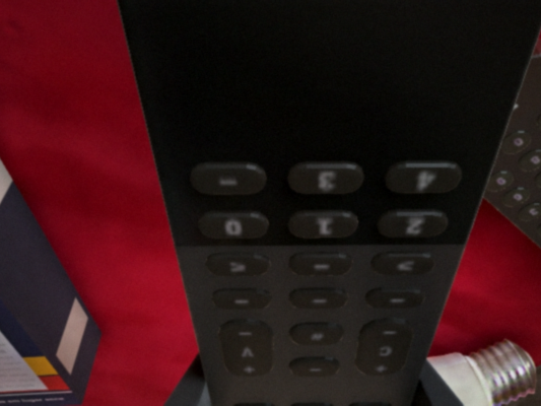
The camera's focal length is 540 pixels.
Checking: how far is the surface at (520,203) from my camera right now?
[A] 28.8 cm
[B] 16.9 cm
[B] 16.9 cm
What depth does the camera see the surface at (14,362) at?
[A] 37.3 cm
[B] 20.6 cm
[B] 20.6 cm
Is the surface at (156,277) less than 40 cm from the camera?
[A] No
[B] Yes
[B] Yes
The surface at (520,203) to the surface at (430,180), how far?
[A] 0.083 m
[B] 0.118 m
[B] 0.118 m
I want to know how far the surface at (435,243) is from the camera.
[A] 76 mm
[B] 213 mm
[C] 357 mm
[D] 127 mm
[A] 76 mm
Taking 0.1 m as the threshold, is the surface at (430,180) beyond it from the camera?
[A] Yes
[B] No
[B] No
